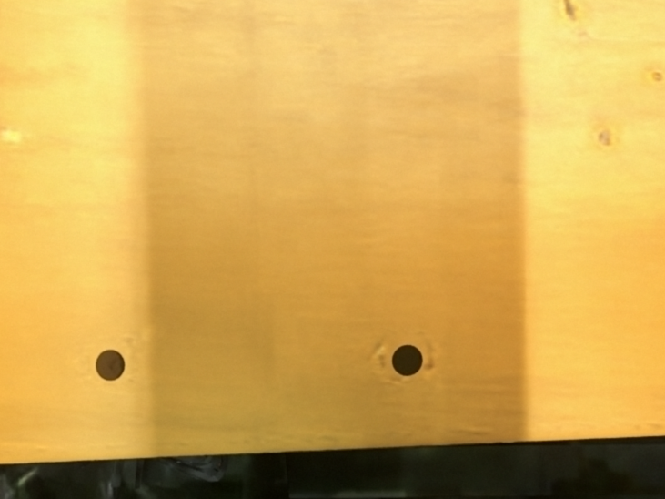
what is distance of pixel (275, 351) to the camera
around 0.27 m
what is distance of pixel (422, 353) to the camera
around 0.27 m
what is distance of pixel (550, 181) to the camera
around 0.27 m
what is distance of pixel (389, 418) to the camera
around 0.27 m
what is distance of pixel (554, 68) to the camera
around 0.27 m
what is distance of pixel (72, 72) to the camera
around 0.27 m
